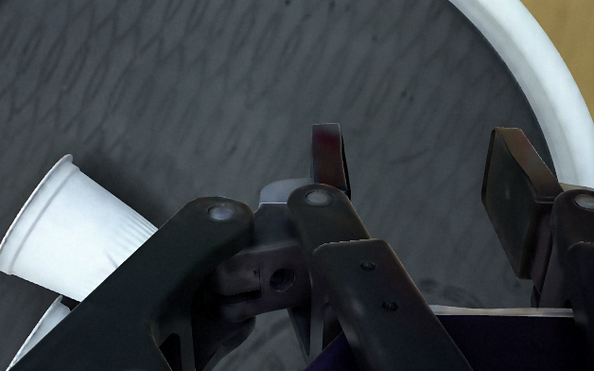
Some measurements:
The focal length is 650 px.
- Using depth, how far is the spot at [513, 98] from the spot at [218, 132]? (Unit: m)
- Approximately 0.116 m.
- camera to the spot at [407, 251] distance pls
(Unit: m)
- Approximately 0.254 m.
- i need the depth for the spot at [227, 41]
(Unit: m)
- Approximately 0.258 m.
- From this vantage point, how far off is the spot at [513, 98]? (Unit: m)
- Approximately 0.250 m.
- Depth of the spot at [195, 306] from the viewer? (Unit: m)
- Approximately 0.130 m.
